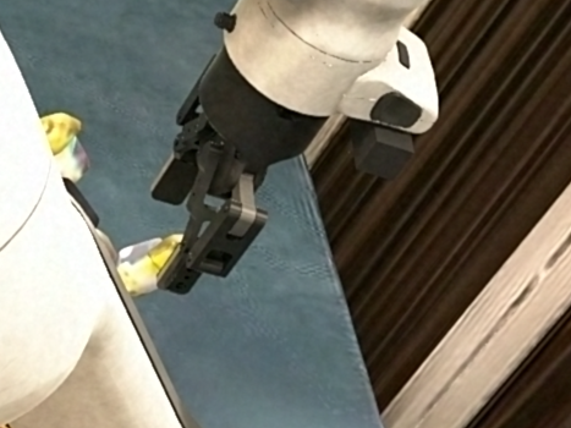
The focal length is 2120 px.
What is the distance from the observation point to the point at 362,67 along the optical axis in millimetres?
1188

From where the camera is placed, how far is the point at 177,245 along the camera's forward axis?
1.29 metres

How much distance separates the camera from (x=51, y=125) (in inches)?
52.64

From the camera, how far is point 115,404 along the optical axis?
0.78m

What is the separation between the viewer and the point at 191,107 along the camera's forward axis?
1329 mm

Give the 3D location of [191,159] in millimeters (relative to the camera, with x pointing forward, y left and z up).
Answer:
(1337, 59, 34)

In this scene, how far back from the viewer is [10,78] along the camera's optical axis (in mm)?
606

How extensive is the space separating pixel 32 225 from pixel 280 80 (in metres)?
0.58

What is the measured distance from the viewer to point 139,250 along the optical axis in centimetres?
133.9

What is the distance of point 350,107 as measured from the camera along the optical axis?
1210 millimetres

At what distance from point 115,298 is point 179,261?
53.3cm

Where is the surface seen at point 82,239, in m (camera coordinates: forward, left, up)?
(0.671, 0.064, -0.008)

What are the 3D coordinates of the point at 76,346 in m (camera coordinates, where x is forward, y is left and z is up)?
(0.656, 0.065, -0.041)

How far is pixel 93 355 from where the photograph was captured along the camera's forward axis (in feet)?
2.49
